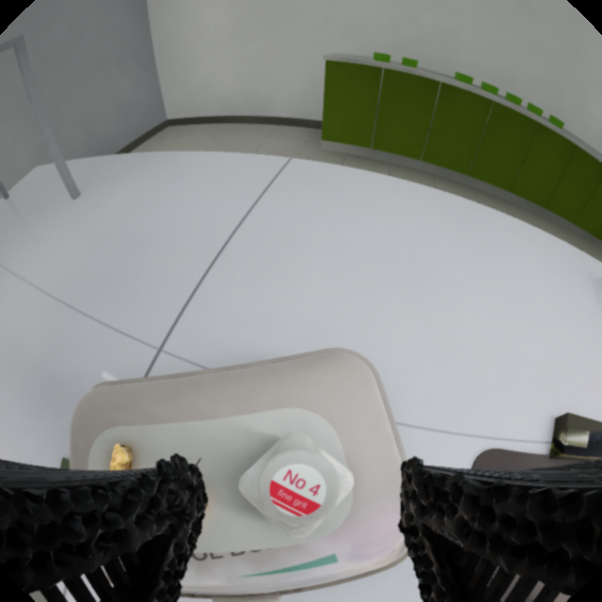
i need the depth for the spot at pixel column 345, row 559
I need it in cm. No need to be exact. Write numbers in words.
Answer: eleven centimetres
i need the depth for the dark angular block at column 572, row 453
I need it in cm. No need to be exact. Write numbers in words.
Answer: twenty centimetres
How far into the scene is the spot at pixel column 94, row 397, counting from the camera in cm? No need to be exact. Write numbers in words.
Answer: seventeen centimetres
So how far away from us is the spot at pixel column 60, row 168 in this picture in cm? No need to be exact. Write numbers in words.
Answer: forty-seven centimetres
